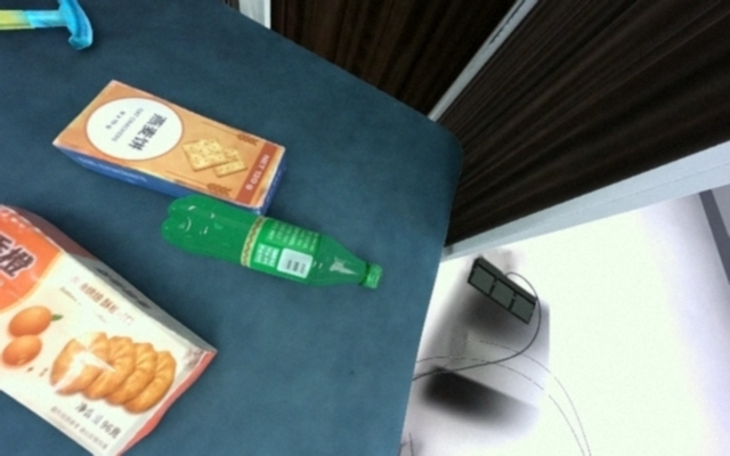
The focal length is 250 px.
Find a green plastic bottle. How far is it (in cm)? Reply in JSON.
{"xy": [227, 237], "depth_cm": 24.9}
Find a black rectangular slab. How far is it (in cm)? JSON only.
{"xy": [485, 271], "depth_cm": 129.2}
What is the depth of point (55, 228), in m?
0.248
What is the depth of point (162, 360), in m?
0.211
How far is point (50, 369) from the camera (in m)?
0.190
